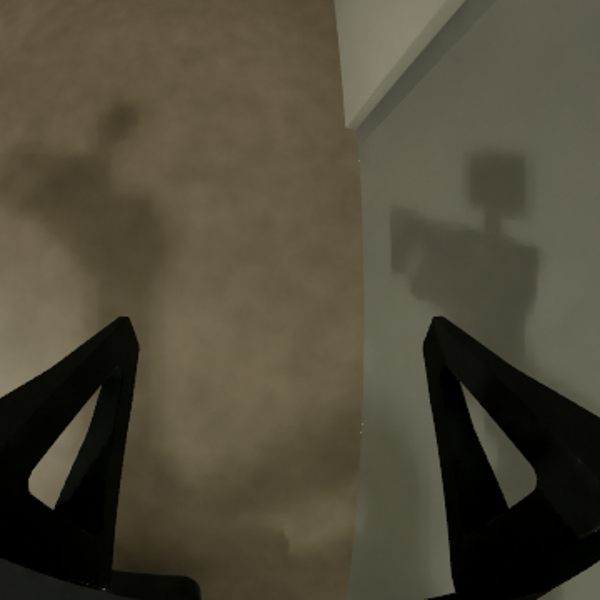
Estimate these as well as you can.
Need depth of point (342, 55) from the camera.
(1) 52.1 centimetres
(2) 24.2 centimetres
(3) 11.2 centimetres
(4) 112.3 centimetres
1
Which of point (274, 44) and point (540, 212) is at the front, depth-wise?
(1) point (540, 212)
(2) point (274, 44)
1
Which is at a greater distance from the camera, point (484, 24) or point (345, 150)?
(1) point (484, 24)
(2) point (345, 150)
2
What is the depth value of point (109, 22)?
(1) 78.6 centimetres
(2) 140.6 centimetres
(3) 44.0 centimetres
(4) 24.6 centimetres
3
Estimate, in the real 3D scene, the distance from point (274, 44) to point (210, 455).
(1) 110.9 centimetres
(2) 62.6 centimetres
2
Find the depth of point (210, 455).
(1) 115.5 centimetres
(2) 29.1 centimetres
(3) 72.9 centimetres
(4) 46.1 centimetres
4
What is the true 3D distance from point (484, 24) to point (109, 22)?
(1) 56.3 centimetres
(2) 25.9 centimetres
1
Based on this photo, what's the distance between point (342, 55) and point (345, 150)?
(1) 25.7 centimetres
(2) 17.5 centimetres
2
